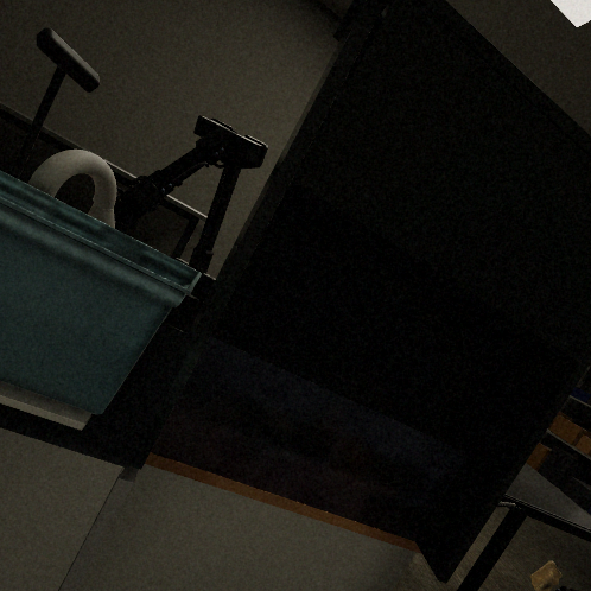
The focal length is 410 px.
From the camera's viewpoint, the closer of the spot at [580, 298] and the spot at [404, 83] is the spot at [404, 83].
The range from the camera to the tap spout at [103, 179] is 41.5 centimeters.
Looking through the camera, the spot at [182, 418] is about 37.9 centimeters away.
